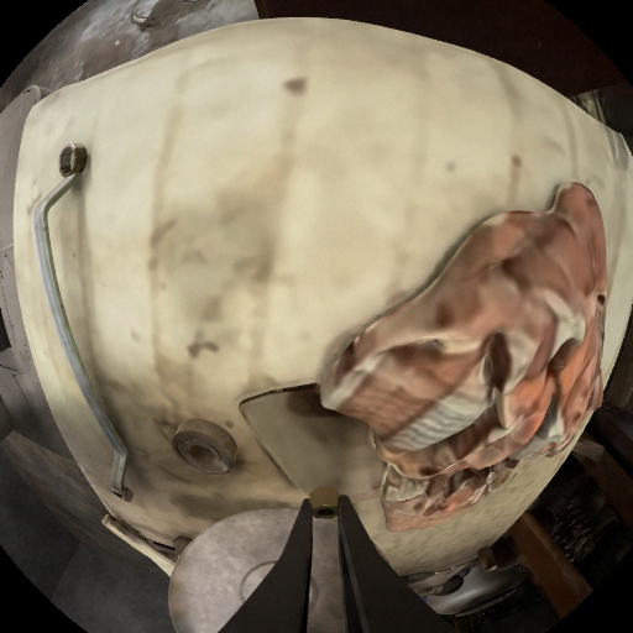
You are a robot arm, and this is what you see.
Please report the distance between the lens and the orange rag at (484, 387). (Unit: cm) 8.2 cm
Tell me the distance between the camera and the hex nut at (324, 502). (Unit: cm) 8.0 cm
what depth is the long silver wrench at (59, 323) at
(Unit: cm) 8.5 cm
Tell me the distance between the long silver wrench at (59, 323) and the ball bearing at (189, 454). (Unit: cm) 9.4 cm
